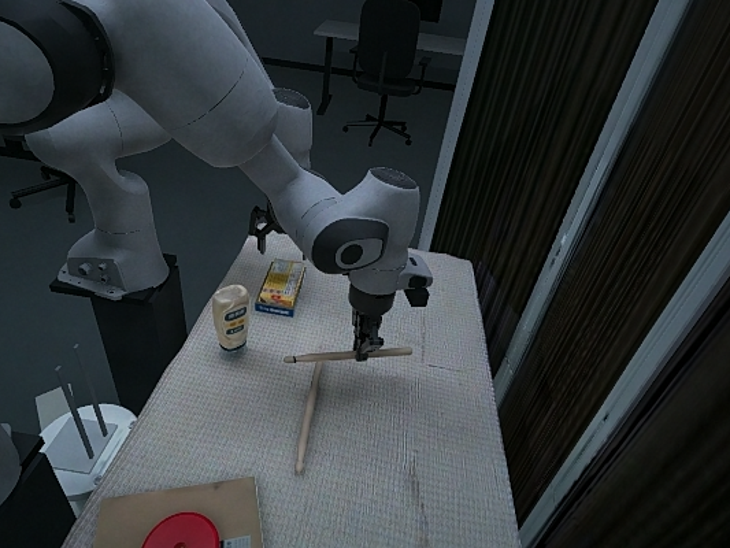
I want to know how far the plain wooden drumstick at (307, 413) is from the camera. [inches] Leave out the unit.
30.7
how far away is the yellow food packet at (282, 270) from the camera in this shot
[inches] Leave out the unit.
41.3
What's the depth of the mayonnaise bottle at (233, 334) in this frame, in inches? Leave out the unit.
32.7
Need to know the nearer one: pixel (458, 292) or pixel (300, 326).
pixel (300, 326)
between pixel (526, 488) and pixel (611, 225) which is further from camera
pixel (526, 488)
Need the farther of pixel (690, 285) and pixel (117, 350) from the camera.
pixel (117, 350)
